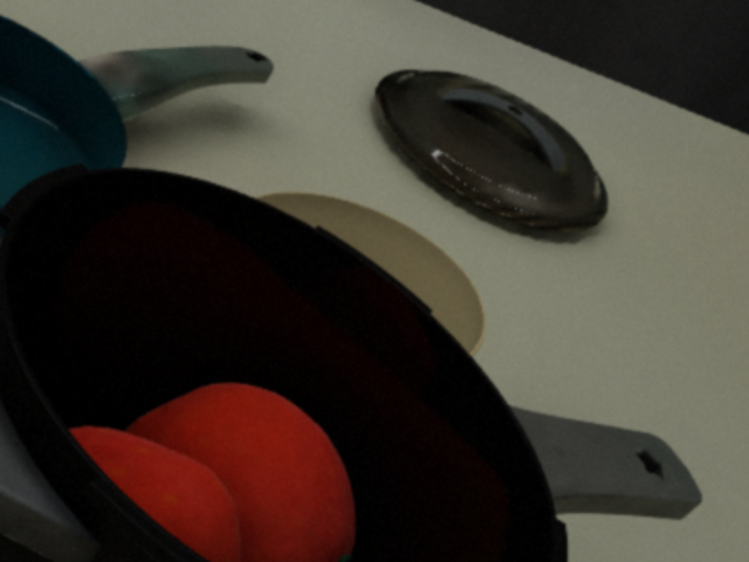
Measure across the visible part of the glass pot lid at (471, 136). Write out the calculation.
Actual size ≈ 11.3 cm
Endpoints: (377, 84), (607, 212)
Size in pixels = sqrt((607 - 377)^2 + (212 - 84)^2) = 263 px
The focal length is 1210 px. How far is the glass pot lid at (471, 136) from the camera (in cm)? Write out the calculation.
Distance from the camera = focal length * actual size / size in pixels = 1210 * 11.3 / 263 = 52.0 cm
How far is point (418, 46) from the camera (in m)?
0.592
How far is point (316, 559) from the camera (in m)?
0.242
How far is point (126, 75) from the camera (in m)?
0.406
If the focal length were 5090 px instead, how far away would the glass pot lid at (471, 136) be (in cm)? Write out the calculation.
Distance from the camera = focal length * actual size / size in pixels = 5090 * 11.3 / 263 = 218.7 cm
